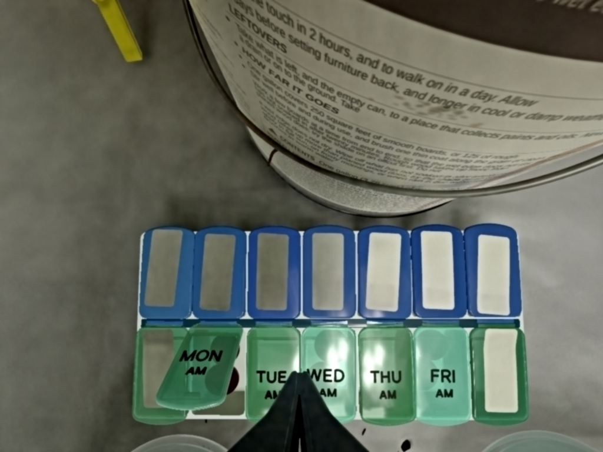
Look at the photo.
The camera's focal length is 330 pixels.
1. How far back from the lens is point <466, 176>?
3.7 in
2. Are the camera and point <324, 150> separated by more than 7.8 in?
no
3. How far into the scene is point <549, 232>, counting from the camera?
7.4 in
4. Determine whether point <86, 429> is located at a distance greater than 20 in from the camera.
no
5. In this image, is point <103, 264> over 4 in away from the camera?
yes
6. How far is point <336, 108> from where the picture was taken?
2.7 in
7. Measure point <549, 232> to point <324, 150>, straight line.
6.4 in
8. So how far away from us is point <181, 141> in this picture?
7.7 in
